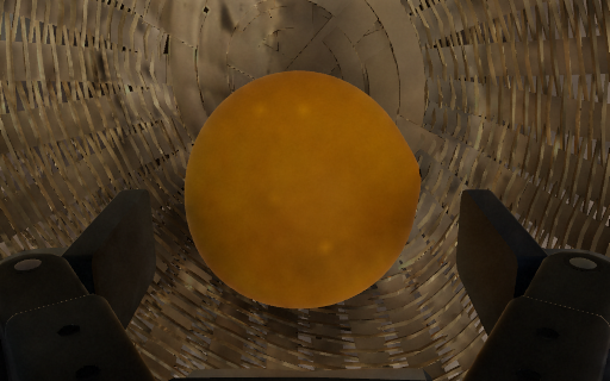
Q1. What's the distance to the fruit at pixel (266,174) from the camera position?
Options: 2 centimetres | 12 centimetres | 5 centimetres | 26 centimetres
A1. 12 centimetres

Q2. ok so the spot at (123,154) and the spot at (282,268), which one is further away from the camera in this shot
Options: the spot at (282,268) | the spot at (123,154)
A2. the spot at (123,154)

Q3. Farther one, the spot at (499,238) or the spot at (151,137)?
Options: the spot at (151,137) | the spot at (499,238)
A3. the spot at (151,137)

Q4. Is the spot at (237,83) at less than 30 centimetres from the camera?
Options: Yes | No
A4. Yes

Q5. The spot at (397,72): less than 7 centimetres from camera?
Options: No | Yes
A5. No

